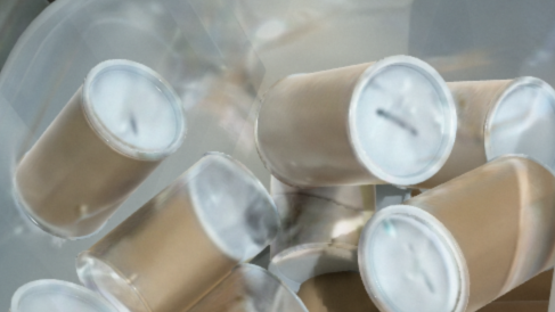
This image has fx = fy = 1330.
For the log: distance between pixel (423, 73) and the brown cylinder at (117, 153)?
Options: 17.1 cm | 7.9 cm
17.1 cm
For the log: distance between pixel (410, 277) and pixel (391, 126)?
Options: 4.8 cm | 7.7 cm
7.7 cm
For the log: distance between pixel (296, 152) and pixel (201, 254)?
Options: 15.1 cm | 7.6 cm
7.6 cm
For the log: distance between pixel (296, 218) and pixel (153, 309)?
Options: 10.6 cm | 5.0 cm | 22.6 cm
10.6 cm
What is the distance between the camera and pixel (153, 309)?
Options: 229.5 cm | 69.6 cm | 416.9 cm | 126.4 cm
69.6 cm
